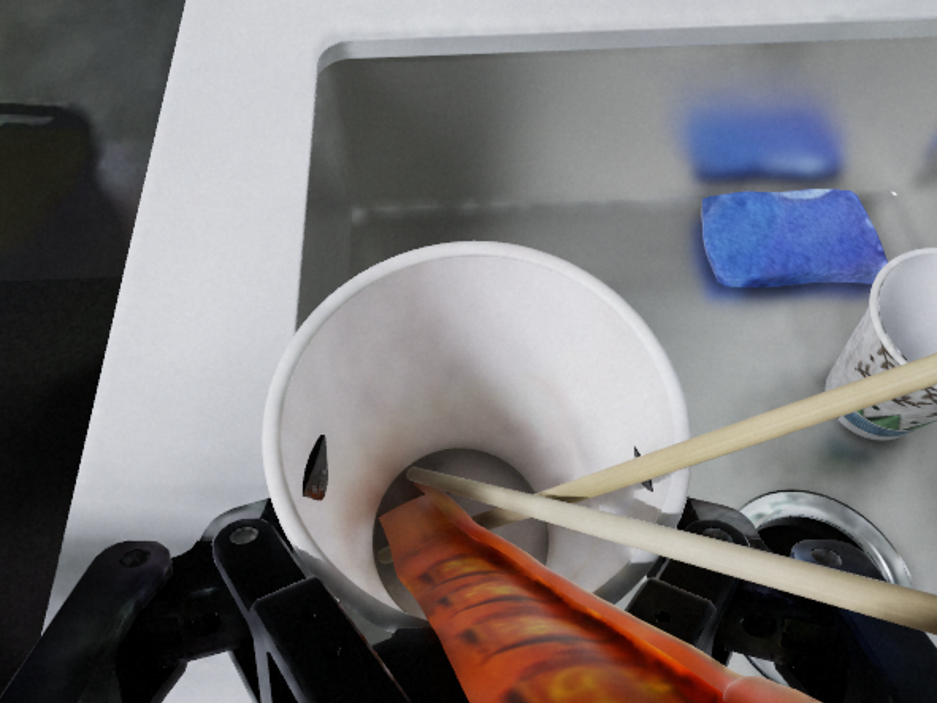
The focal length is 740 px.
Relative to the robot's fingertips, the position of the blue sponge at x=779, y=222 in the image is higher.
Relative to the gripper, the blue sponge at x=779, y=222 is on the right.
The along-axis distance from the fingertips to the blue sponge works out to 0.345 meters.
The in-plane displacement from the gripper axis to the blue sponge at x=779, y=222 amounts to 0.223 meters right and 0.027 meters down.
